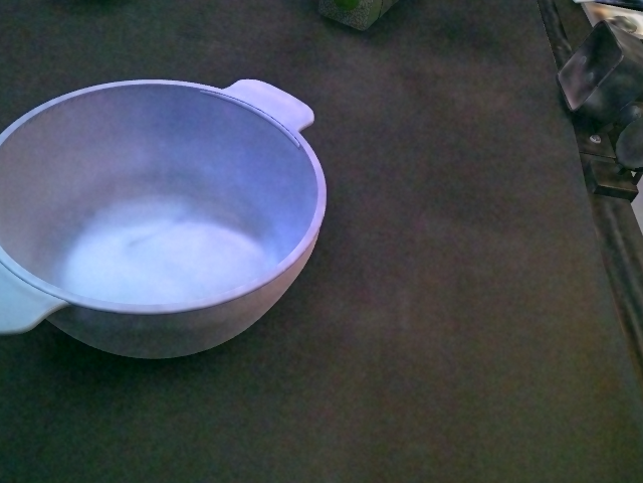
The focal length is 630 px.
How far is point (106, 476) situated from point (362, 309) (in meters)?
0.117

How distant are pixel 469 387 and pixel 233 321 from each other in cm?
10.2

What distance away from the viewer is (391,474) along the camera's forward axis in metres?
0.221

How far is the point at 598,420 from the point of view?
0.248m

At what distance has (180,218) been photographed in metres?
0.283

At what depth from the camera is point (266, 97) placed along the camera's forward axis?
27.0cm

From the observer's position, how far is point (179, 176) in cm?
29.1

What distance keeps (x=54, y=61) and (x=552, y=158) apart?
0.285 meters

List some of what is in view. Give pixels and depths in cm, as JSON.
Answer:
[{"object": "pot", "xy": [224, 174], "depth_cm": 28.8}]

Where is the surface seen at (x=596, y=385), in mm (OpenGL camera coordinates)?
(113, -59, -259)

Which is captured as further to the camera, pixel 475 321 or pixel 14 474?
pixel 475 321

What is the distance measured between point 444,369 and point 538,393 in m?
0.038

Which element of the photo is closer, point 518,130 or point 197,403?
point 197,403

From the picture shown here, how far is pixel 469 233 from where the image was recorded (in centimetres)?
30.9

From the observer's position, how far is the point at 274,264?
0.270m

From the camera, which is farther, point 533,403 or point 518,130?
point 518,130

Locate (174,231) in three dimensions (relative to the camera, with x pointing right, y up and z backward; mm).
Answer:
(-65, 4, -277)

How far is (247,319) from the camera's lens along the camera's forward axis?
21.5cm
